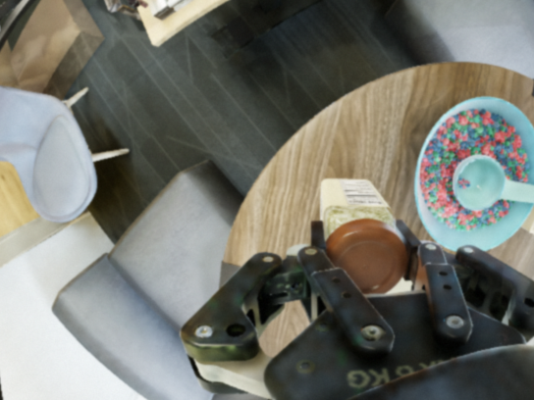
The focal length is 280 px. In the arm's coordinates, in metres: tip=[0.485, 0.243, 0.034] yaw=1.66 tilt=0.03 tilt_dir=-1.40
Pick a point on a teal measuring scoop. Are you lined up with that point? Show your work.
Teal measuring scoop: at (488, 178)
Where the gripper would land: (344, 200)
Offset right in the picture ≈ 0.175 m
Offset up in the picture ≈ 0.010 m
Picture right, in the arm's axes = (cos(yaw), sin(yaw)) = (cos(1.66), sin(1.66)) = (-0.089, 0.996)
Picture up, in the arm's axes = (-sin(yaw), cos(yaw)) = (-0.996, -0.089)
Move = offset right × picture right + offset up × picture up = 0.175 × (-0.089, 0.996) + 0.010 × (-0.996, -0.089) = (-0.026, 0.173) m
Goal = tip + move = (0.485, 0.243) + (-0.026, 0.173) = (0.459, 0.416) m
Length of the move = √((-0.026)² + 0.173²) = 0.175 m
Lined up (within 0.02 m)? 0.175 ≥ 0.02, so no
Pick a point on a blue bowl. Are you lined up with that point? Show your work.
Blue bowl: at (526, 133)
Where the gripper would land: (344, 200)
Offset right in the picture ≈ 0.219 m
Offset up in the picture ≈ 0.069 m
Picture right, in the arm's axes = (cos(yaw), sin(yaw)) = (cos(1.66), sin(1.66)) = (-0.089, 0.996)
Picture up, in the arm's axes = (-sin(yaw), cos(yaw)) = (-0.996, -0.089)
Move = offset right × picture right + offset up × picture up = 0.219 × (-0.089, 0.996) + 0.069 × (-0.996, -0.089) = (-0.088, 0.212) m
Goal = tip + move = (0.485, 0.243) + (-0.088, 0.212) = (0.397, 0.455) m
Length of the move = √((-0.088)² + 0.212²) = 0.230 m
Lined up (within 0.02 m)? 0.230 ≥ 0.02, so no
